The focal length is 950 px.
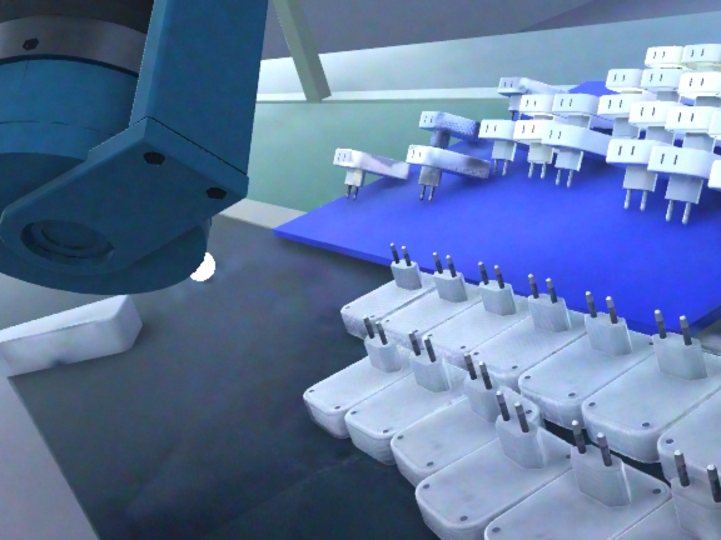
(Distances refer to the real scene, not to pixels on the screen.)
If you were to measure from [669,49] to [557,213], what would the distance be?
1.167ft

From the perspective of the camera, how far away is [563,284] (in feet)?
2.407

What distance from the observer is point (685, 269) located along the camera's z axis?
690 millimetres

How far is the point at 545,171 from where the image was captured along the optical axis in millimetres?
996

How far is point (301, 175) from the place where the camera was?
1.462m

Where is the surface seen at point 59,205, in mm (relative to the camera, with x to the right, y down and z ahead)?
(-76, -16, 241)

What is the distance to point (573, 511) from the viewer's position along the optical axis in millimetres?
460

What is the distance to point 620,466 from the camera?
1.468 feet

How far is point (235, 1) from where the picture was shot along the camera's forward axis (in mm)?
255

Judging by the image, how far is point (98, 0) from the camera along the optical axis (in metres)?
0.250

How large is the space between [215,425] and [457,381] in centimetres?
20.8

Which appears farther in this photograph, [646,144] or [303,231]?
[303,231]

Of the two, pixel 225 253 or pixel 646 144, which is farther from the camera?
pixel 225 253

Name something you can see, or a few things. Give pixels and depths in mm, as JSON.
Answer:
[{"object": "white block", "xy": [88, 341], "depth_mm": 952}, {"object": "white adapter", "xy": [602, 358], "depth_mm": 590}]

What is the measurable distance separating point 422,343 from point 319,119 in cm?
122.6

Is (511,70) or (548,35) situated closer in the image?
(511,70)

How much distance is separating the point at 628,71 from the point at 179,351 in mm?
589

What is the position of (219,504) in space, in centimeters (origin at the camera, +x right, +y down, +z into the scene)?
(-9.1, 15.2, 61.6)
